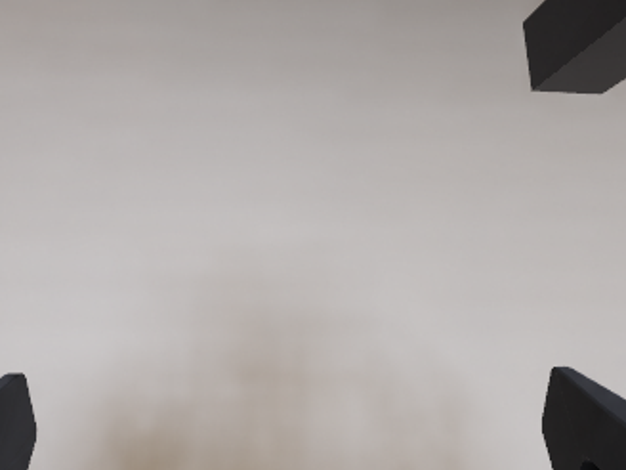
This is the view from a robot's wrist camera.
Prompt: what is distance of the surface at (478,174) to the camera
(in cm) Digits only.
Response: 27.6

Prompt: How far would I have to move to get from the surface at (323,432) to the surface at (478,174) in a straight line, in cm? Digits only.
Response: 12.4

Prompt: Tell me how far into the scene the surface at (344,239) sits, measured from the camera. (in cm) Digits only.
Response: 26.0

Prompt: What depth would a depth sensor at the camera report for the surface at (359,159), in cm? Digits only.
Response: 26.7

Prompt: depth of the surface at (323,432)
(in cm) Digits only.
Response: 24.5

Prompt: Tell me how far into the scene the surface at (479,237) sits, measured from the camera. (in cm) Digits only.
Response: 27.1

Prompt: Estimate depth: the surface at (521,348). (in cm) Digits only.
Response: 26.5

